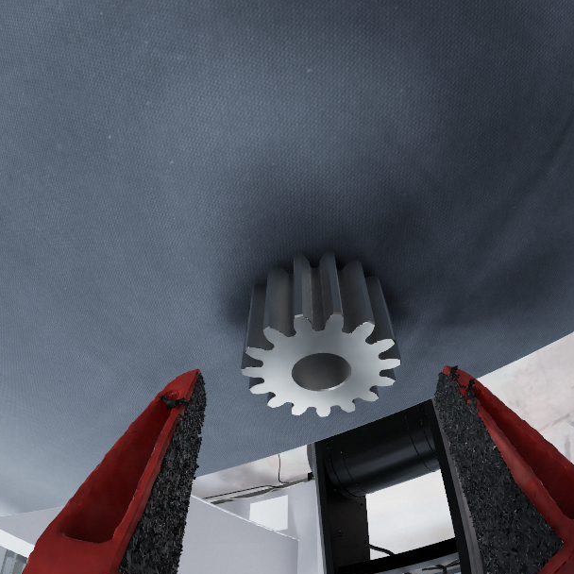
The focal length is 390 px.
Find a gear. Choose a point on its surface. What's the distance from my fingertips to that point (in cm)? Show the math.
Where the fingertips would meet: at (324, 401), depth ≈ 10.1 cm
Gear: at (315, 346), depth ≈ 9.4 cm
Forward = object depth - fingertip depth = 9.4 - 10.1 = -0.7 cm
Right of the fingertips ≈ -0.3 cm
Down from the fingertips ≈ -1.5 cm
Total distance = √(forward² + right² + down²) = √((-0.7)² + (-0.3)² + (-1.5)²) = 1.7 cm
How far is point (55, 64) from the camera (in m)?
0.068
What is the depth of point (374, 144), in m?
0.086
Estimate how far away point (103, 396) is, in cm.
15.4
